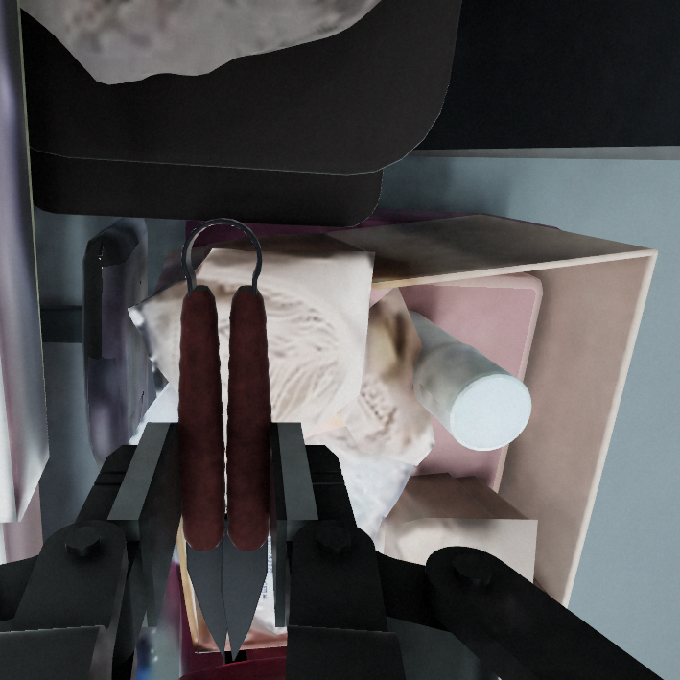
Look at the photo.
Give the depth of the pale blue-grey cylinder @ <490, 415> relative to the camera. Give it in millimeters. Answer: 439 millimeters
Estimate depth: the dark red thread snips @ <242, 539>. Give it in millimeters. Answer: 125 millimeters
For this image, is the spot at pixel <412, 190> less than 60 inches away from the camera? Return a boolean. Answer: true
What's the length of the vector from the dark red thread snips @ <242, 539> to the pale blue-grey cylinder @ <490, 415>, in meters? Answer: 0.340 meters
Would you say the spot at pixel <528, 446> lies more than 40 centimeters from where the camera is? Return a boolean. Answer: true
